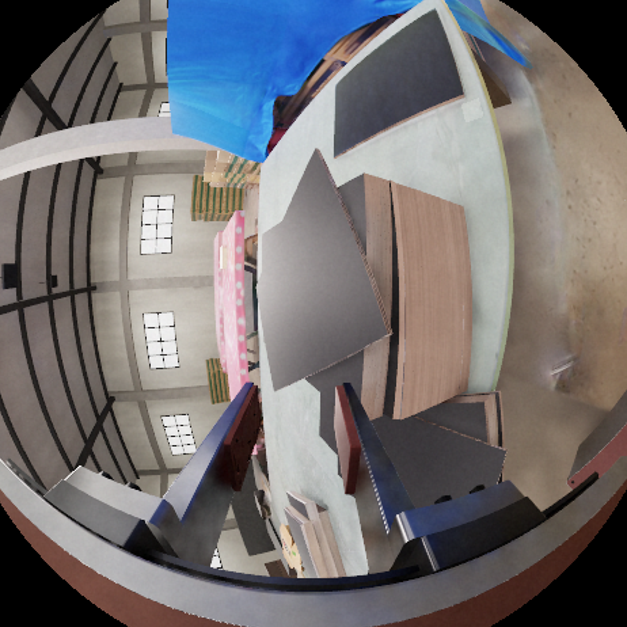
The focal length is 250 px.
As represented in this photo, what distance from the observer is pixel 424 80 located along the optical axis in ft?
0.850

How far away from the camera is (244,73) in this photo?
2.489 ft

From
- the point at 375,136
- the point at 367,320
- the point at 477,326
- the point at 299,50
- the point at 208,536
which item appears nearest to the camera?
the point at 208,536

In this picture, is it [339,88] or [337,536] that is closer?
[339,88]

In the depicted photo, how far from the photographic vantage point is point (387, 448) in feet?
1.231

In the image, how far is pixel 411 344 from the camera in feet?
0.792

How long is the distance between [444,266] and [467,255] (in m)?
0.056

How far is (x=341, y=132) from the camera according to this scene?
19.57 inches

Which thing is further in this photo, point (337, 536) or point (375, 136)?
point (337, 536)

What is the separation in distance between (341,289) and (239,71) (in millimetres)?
1247

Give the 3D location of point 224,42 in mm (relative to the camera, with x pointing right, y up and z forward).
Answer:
(-348, 1077, 527)

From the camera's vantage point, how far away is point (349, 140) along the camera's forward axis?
47.3cm

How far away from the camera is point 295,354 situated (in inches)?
14.97

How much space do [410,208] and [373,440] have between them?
0.240 metres

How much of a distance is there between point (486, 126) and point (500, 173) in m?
0.072

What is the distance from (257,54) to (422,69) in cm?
89.4

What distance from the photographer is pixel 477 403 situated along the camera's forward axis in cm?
23.6

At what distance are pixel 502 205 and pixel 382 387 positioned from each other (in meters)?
0.261

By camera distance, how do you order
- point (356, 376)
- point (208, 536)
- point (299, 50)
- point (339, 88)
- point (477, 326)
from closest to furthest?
point (208, 536) → point (356, 376) → point (477, 326) → point (339, 88) → point (299, 50)

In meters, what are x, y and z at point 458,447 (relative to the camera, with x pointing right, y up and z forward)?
(0.183, -0.169, 0.250)

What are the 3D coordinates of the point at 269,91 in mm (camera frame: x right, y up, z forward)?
(-225, 1157, 933)

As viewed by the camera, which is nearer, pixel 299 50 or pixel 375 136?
pixel 375 136

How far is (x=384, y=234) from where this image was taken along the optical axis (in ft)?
0.742
